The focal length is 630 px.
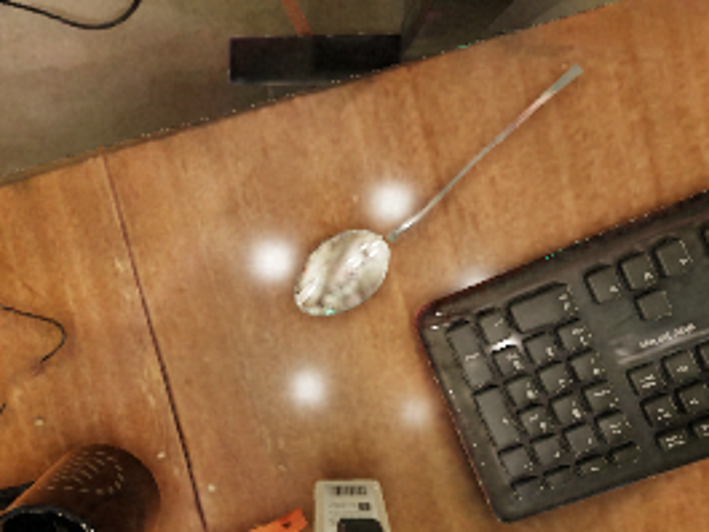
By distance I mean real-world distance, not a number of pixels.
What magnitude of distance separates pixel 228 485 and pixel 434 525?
0.441 feet

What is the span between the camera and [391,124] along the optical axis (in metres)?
0.398

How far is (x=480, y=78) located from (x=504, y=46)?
22 millimetres

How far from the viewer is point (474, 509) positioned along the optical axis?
421 millimetres

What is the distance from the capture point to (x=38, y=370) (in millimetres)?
397

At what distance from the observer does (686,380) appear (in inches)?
15.86

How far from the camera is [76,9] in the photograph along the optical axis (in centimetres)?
111.0

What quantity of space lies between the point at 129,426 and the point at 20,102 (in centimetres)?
96.5

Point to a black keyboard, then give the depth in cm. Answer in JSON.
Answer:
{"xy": [611, 354], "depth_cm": 40.1}

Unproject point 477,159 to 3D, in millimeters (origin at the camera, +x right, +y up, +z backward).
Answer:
(69, 63, -397)

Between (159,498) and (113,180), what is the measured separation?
0.699 ft

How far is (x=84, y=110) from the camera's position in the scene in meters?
1.127

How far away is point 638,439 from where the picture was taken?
0.403m

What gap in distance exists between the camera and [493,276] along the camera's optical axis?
0.403 metres

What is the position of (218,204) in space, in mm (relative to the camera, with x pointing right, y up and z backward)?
(-88, 39, -395)
